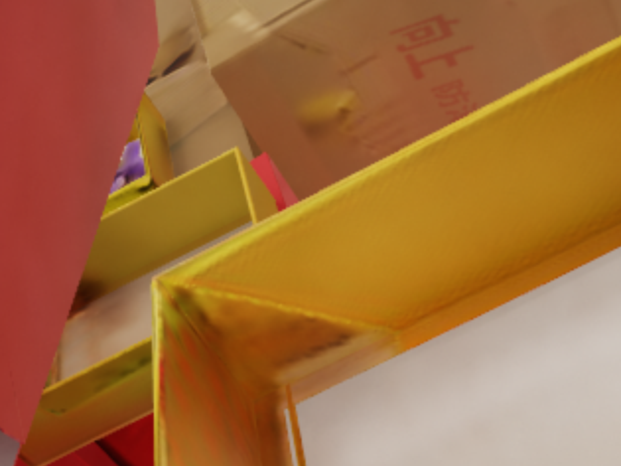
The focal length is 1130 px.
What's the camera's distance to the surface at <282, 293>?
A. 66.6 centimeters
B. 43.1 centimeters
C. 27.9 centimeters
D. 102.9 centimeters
C. 27.9 centimeters
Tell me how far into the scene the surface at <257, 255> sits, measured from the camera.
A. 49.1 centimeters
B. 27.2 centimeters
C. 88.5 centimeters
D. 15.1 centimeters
B. 27.2 centimeters
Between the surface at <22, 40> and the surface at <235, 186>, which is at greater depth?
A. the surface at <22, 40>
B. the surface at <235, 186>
B. the surface at <235, 186>
